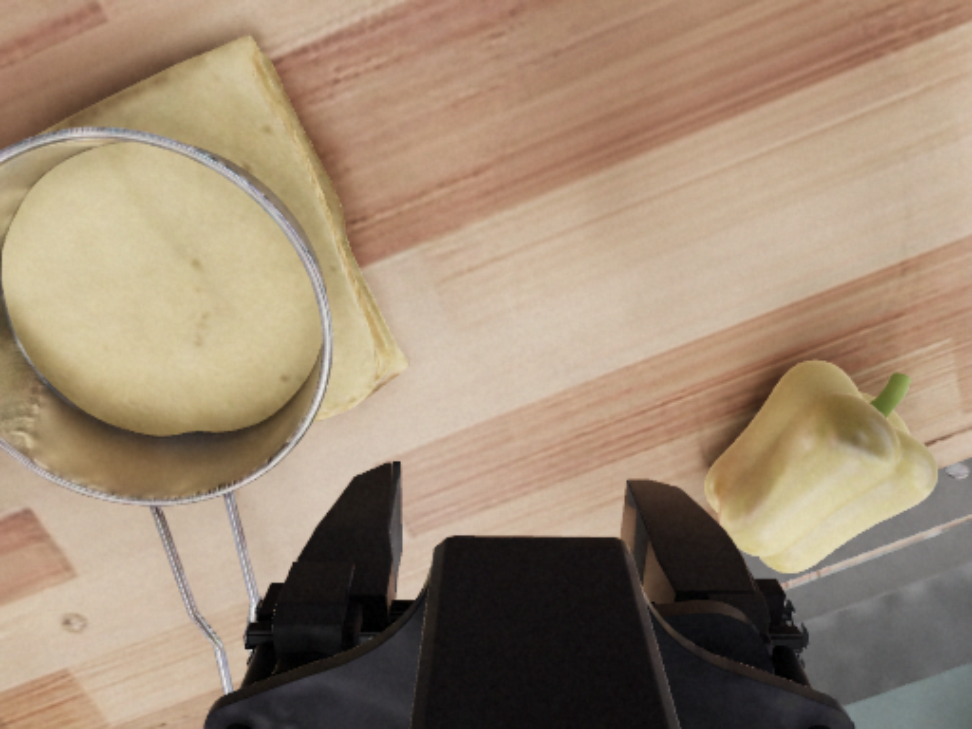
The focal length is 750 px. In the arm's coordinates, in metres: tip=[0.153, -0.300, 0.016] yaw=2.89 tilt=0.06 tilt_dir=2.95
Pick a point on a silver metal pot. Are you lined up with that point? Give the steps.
Silver metal pot: at (54, 450)
Where the gripper would land: (493, 401)
Offset right in the image ≈ -0.124 m
Offset up in the image ≈ 0.000 m
Image right, in the arm's axes = (cos(yaw), sin(yaw)) = (cos(2.89), sin(2.89)) = (-0.969, 0.249)
Image up, in the arm's axes = (-sin(yaw), cos(yaw)) = (-0.249, -0.969)
Move = offset right * image right + offset up * image up = -0.124 * (-0.969, 0.249) + 0.000 * (-0.249, -0.969) = (0.120, -0.031) m
New position = tip + move = (0.153, -0.300) + (0.120, -0.031) = (0.273, -0.331) m
Distance to move = sqrt(0.120^2 + (-0.031)^2) = 0.124 m
Lined up (within 0.02 m)? 0.124 >= 0.02, so no
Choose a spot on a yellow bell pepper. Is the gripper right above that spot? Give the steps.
Yellow bell pepper: at (809, 492)
Where the gripper would land: (493, 401)
Offset right in the image ≈ 0.088 m
Offset up in the image ≈ -0.013 m
Image right, in the arm's axes = (cos(yaw), sin(yaw)) = (cos(2.89), sin(2.89)) = (-0.969, 0.249)
Image up, in the arm's axes = (-sin(yaw), cos(yaw)) = (-0.249, -0.969)
Move = offset right * image right + offset up * image up = 0.088 * (-0.969, 0.249) + (-0.013) * (-0.249, -0.969) = (-0.082, 0.035) m
New position = tip + move = (0.153, -0.300) + (-0.082, 0.035) = (0.071, -0.265) m
Distance to move = sqrt((-0.082)^2 + 0.035^2) = 0.089 m
Lined up (within 0.02 m)? 0.089 >= 0.02, so no
